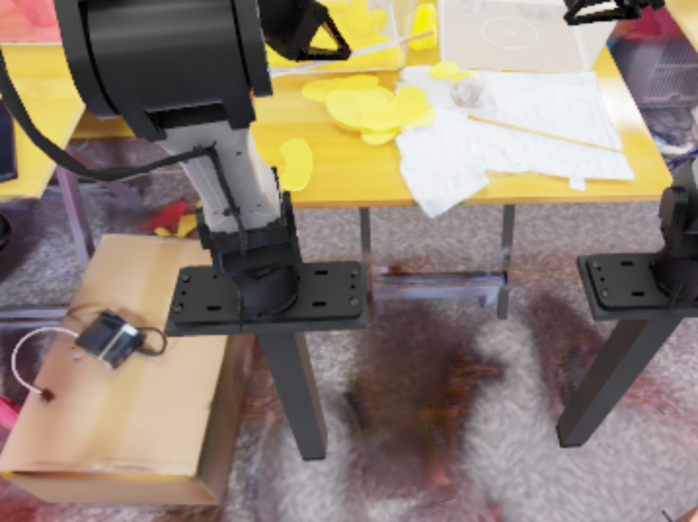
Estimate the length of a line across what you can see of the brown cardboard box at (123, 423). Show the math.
Actual span ≈ 23.6 cm
Opposite edges: (122, 504), (125, 358)
Span in the image = √((125 − 122)² + (504 − 358)²) = 146 px
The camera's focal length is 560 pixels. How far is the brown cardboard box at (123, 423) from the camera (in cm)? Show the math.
Distance = focal length × actual span / span in the image = 560 × 23.6 / 146 = 90.5 cm
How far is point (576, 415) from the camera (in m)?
0.931
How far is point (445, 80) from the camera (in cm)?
90.9
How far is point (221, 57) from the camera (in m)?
0.280
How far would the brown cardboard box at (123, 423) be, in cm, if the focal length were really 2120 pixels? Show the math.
Distance = focal length × actual span / span in the image = 2120 × 23.6 / 146 = 342.7 cm
